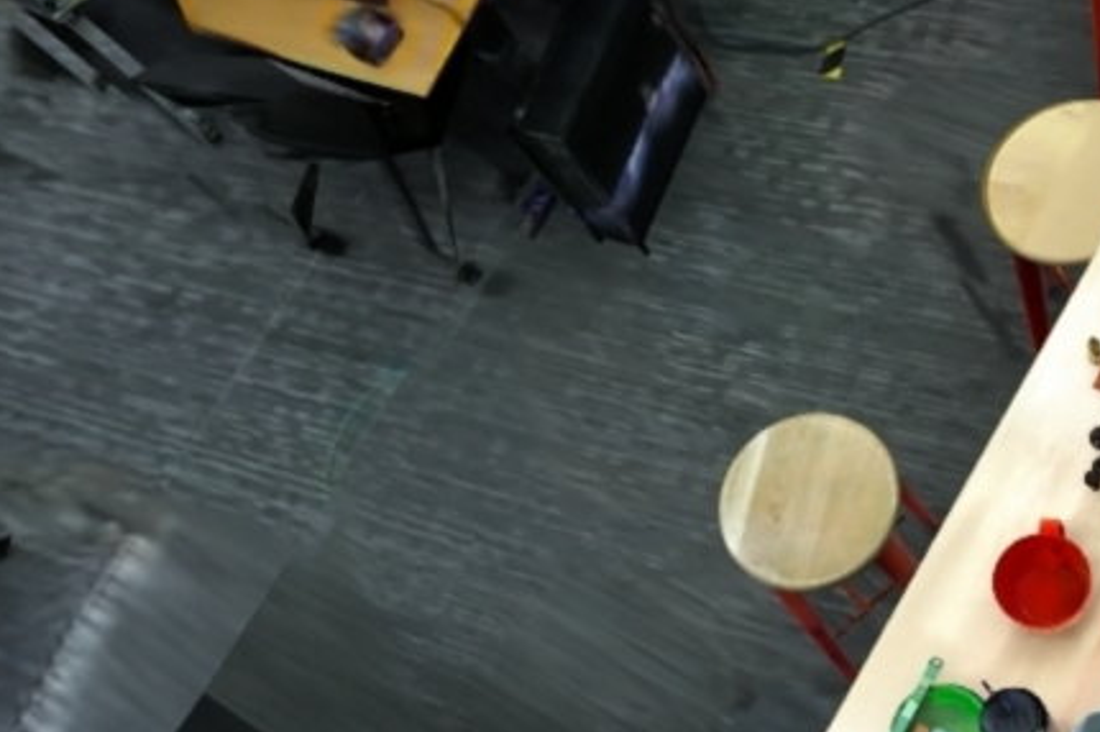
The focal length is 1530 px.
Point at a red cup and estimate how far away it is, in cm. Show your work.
Pixel: (1042, 602)
Opposite edges: (1012, 542), (1076, 619)
Span in pixels = √((1076 − 1012)² + (619 − 542)²) = 100 px
Real span ≈ 14.4 cm
Depth = focal length × real span / span in pixels = 1530 × 14.4 / 100 = 220.3 cm
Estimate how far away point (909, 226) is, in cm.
361.5
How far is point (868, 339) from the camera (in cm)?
355.0
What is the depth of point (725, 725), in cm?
334.8
